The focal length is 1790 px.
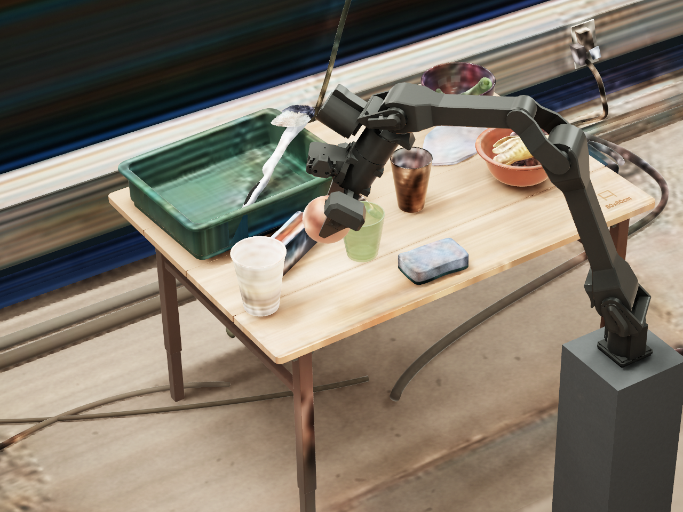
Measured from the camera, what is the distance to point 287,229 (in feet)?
9.99

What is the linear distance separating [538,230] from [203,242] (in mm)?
582

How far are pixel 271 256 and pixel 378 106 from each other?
0.35 metres

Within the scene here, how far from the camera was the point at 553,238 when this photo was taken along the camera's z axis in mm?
3097

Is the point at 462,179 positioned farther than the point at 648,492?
Yes

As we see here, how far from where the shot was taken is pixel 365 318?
2920 mm

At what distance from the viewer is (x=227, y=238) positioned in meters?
3.06

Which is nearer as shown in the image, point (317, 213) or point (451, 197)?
point (317, 213)

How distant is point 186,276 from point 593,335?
69.6 cm

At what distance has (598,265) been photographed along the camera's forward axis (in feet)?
8.97

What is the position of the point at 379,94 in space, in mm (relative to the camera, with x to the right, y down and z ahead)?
(58, -247, 2742)

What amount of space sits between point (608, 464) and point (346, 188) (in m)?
0.61

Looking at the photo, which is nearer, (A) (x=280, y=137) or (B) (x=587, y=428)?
(B) (x=587, y=428)

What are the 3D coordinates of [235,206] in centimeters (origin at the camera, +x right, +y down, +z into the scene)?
(-18.7, -8.8, 317.0)

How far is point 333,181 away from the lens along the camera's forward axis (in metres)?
2.76

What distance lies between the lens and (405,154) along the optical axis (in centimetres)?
316.5

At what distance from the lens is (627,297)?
2.73 m

